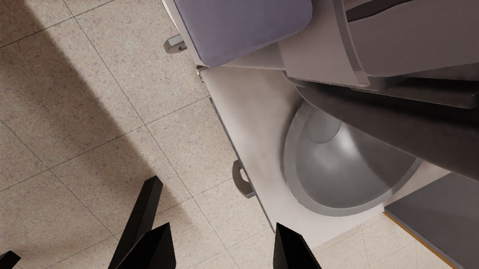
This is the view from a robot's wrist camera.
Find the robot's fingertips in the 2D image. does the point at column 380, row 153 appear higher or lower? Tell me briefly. In the 2D image, the point at column 380, row 153 appears higher than the robot's fingertips.
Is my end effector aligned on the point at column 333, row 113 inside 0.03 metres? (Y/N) N.
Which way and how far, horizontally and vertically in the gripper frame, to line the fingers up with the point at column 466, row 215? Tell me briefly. It's 0.250 metres to the right and 0.085 metres down.
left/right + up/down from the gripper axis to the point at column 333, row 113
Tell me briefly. It's 0.055 metres to the right and 0.047 metres up.
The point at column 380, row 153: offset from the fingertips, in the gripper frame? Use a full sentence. It's 0.180 metres to the right, 0.037 metres down and 0.155 metres forward.
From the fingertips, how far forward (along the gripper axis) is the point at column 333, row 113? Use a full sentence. The along-axis distance from the fingertips to the point at column 333, row 113 works out to 0.037 metres.
